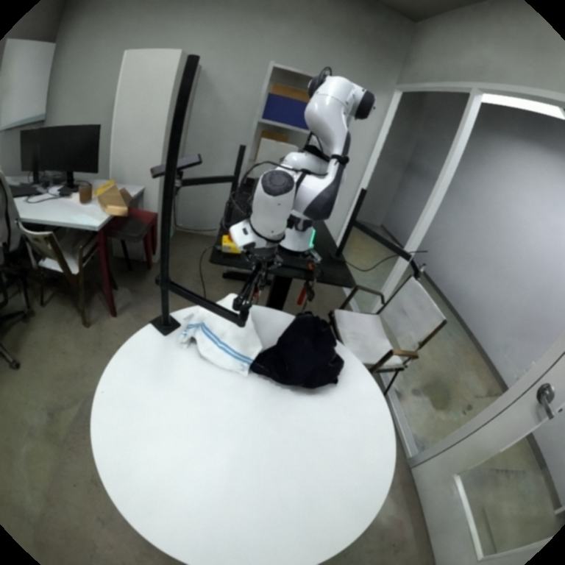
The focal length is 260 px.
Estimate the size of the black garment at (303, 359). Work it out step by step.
Physical size ≈ 21.1 cm
Edge pixels: (279, 336), (328, 384)
Size in pixels = √((328 - 279)² + (384 - 336)²) = 69 px
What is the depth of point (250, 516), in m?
0.40
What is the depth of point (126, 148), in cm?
147.4
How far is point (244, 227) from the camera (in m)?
0.59
